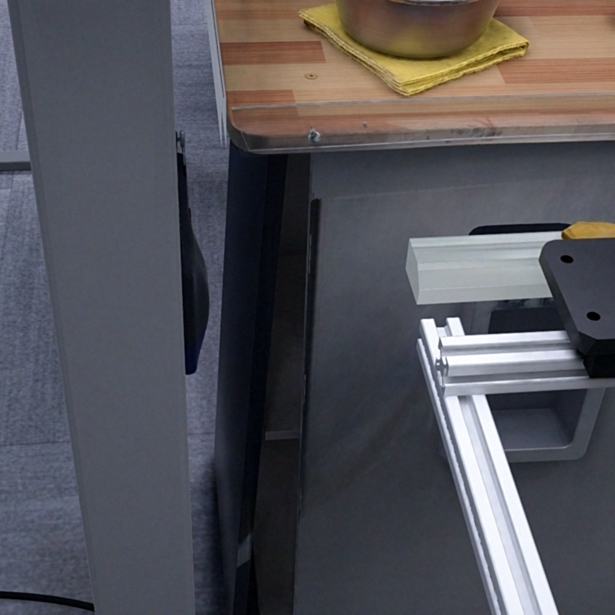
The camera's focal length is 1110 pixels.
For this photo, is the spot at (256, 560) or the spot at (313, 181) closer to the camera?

The spot at (313, 181)

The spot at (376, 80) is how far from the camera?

69.3 cm

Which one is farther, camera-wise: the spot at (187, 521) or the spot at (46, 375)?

The spot at (46, 375)

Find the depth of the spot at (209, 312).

142.6 cm

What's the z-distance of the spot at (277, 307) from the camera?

101.3 cm

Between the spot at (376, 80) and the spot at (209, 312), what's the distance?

76.6 cm

